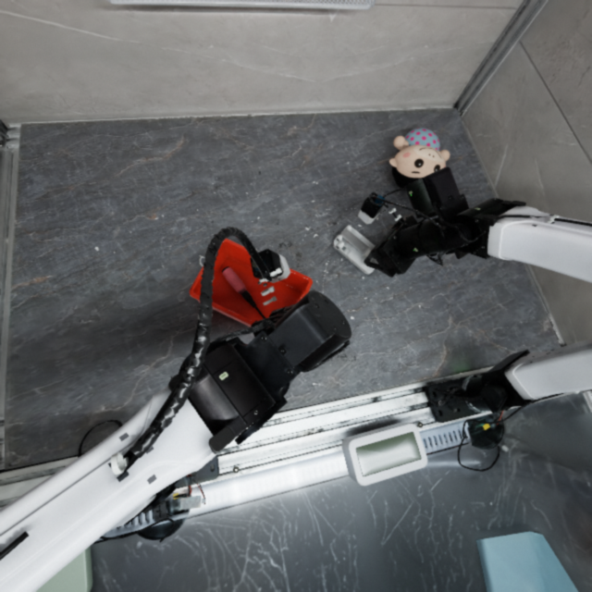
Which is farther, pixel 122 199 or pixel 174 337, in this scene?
pixel 122 199

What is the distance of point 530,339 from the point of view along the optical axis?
735 mm

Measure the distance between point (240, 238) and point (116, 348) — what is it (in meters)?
0.42

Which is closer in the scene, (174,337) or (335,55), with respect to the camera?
(174,337)

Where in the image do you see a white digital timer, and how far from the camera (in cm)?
[404, 449], 57.0 cm

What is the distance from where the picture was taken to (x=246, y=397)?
26.5cm

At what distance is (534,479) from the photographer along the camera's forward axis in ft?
2.08

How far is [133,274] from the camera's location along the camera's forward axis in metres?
0.66

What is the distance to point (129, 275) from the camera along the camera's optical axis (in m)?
0.66

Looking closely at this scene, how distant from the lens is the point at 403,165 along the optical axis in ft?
2.47

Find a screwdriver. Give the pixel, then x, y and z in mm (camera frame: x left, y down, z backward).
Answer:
(228, 276), at (134, -40, -656)

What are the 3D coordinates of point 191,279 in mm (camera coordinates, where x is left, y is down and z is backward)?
(212, -33, -669)

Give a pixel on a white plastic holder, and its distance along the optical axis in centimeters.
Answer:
(352,243), 72.0 centimeters

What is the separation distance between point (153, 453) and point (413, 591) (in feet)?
1.91

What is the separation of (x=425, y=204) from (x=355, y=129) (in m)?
0.46

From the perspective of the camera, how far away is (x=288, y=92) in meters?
0.83

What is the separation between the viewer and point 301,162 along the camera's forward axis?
0.80 meters

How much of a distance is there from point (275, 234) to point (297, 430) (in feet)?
1.34

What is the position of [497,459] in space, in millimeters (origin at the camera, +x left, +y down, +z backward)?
(-378, 307, -617)

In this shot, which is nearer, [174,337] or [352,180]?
[174,337]
